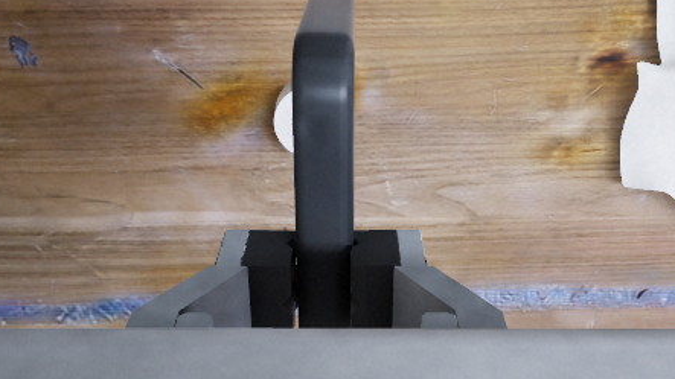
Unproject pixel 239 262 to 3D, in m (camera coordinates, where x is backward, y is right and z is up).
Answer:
(-0.143, -0.019, -0.014)

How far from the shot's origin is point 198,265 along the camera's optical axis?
1.937 feet

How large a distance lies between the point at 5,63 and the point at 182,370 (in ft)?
1.57

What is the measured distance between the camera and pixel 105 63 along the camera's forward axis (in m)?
0.52

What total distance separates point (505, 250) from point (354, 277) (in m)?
0.47

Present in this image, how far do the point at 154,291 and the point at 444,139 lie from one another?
0.850 feet

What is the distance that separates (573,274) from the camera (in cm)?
60.4

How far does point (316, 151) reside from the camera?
14.0cm

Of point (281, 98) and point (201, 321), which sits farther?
point (281, 98)

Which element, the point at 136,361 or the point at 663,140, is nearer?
the point at 136,361

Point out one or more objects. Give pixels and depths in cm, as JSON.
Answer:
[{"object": "black phone", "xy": [314, 81], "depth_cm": 13.6}]

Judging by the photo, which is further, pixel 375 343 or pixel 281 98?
pixel 281 98

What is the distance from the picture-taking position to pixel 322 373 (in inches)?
3.91

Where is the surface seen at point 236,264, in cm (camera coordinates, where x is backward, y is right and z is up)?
(-14.2, -1.9, -1.4)

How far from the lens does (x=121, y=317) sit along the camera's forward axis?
1.999 feet

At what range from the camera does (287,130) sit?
1.694 feet

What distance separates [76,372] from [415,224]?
48.9cm

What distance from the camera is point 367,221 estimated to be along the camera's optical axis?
0.58 m
